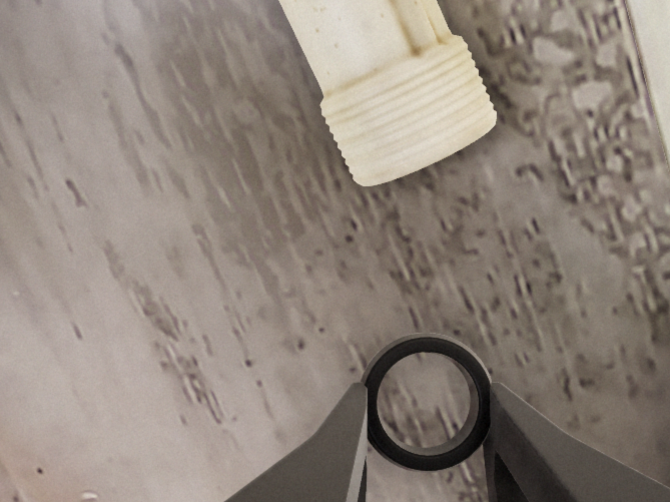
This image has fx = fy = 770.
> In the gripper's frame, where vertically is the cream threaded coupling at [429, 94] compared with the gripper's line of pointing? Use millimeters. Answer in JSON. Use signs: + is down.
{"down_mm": -63}
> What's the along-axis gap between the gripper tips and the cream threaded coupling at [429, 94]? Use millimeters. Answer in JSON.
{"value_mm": 7}
